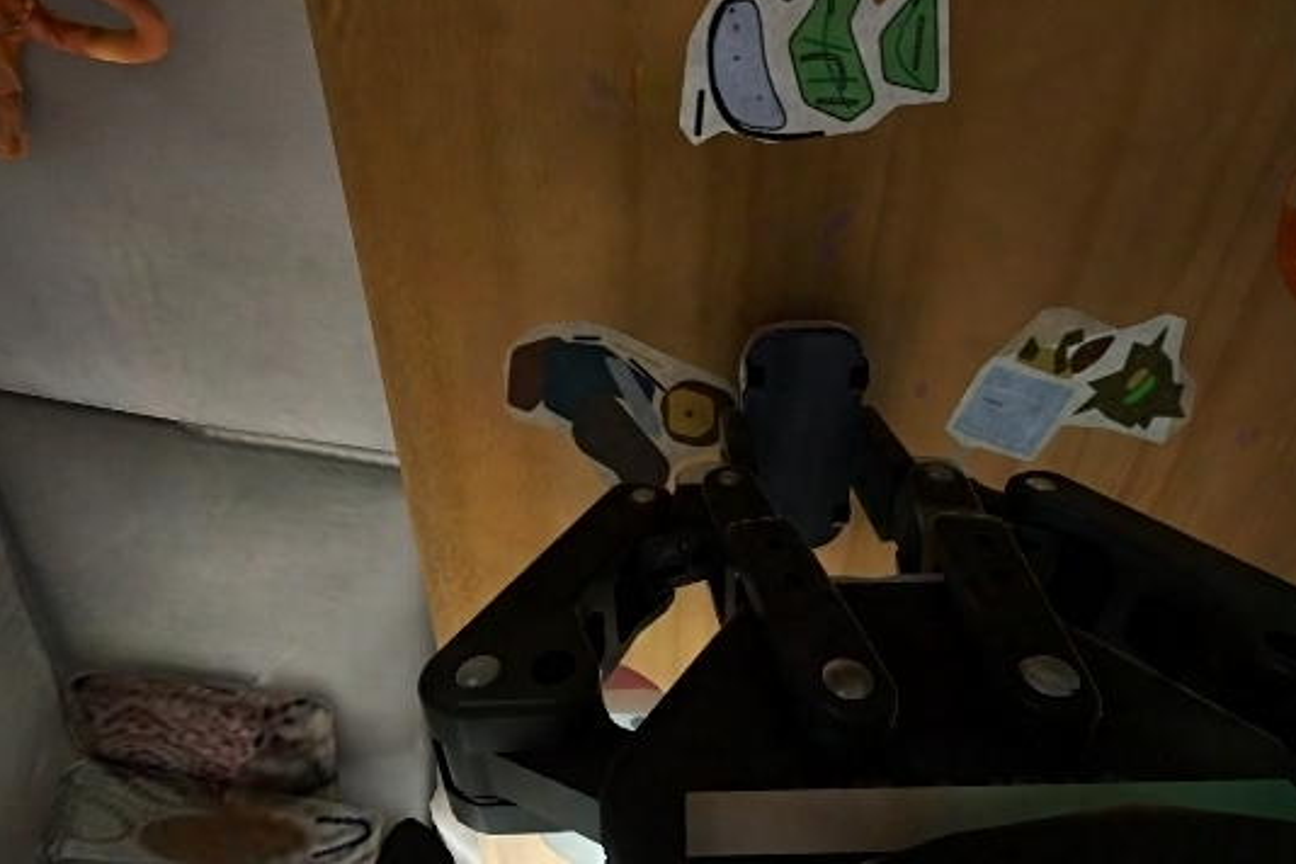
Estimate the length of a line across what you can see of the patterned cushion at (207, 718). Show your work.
Actual span ≈ 14.7 cm
Edge pixels: (197, 776), (213, 686)
Span in the image = √((213 - 197)² + (776 - 686)²) = 91 px
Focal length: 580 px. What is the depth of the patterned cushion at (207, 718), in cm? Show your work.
Depth = focal length · actual span / span in the image = 580 · 14.7 / 91 = 93.7 cm
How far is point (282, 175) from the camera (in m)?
0.611
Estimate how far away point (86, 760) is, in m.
0.885
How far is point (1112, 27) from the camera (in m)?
0.135
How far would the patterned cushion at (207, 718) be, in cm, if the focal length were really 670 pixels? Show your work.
Depth = focal length · actual span / span in the image = 670 · 14.7 / 91 = 108.2 cm
